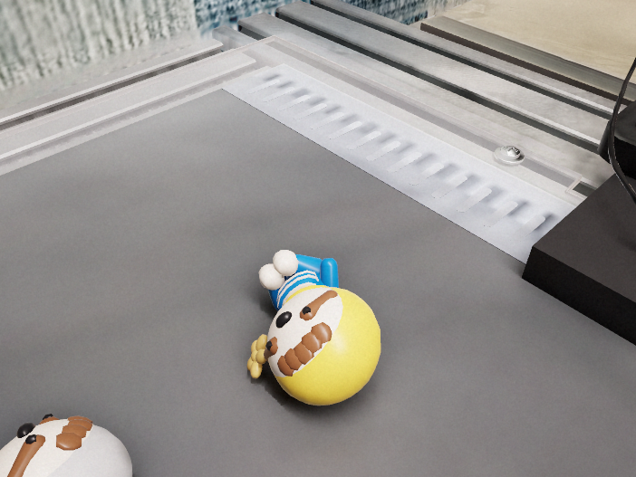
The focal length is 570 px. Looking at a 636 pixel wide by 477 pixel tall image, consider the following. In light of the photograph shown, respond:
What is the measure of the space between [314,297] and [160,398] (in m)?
0.050

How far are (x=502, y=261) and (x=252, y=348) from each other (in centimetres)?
8.7

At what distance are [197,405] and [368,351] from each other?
0.048 m

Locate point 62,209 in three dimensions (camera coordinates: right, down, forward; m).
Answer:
(-0.092, -0.010, 0.206)

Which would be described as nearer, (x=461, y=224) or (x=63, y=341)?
(x=63, y=341)

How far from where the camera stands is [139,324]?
166 millimetres

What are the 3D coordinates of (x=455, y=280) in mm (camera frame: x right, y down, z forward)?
(43, 13, 180)

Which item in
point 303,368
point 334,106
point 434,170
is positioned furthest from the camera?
point 334,106

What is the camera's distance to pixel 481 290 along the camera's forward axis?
17.6 centimetres

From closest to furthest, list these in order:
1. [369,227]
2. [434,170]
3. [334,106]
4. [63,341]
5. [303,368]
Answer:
[303,368], [63,341], [369,227], [434,170], [334,106]

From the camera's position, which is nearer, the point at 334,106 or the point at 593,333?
the point at 593,333

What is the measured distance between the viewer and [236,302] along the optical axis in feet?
0.566

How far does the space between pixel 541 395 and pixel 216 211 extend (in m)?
0.121

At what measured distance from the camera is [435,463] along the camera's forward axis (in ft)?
0.443

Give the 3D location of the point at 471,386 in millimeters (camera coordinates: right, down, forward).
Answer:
(40, 39, 151)

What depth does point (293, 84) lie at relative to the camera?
0.277 metres

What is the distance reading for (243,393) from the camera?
149mm

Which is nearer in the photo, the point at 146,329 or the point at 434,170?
the point at 146,329

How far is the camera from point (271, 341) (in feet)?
0.444

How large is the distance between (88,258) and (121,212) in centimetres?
2.4

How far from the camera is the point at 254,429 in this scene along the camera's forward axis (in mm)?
142

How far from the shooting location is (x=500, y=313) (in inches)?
6.67

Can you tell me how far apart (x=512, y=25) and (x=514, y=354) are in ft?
0.786
